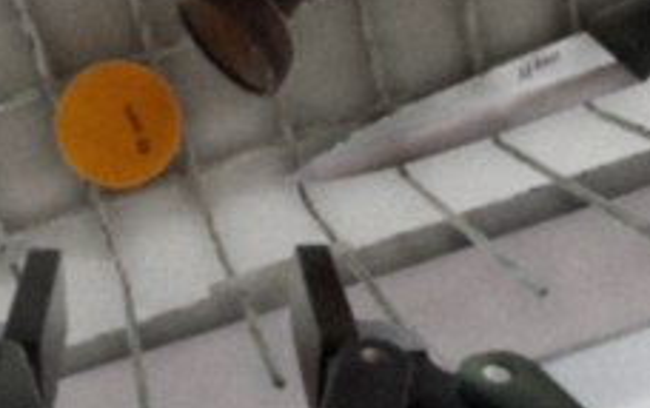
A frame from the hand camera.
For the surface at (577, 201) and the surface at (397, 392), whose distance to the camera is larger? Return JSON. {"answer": "surface at (577, 201)"}
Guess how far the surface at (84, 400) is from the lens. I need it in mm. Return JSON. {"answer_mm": 239}
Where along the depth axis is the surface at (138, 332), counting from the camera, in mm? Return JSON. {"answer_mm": 257}
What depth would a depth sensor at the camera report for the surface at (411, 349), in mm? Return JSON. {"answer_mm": 153}
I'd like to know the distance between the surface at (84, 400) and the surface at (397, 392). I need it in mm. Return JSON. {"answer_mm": 136}
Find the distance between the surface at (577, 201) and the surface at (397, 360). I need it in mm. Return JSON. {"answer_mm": 158}
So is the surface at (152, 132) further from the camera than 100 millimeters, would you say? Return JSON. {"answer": true}
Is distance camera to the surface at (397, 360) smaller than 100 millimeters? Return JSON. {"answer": false}
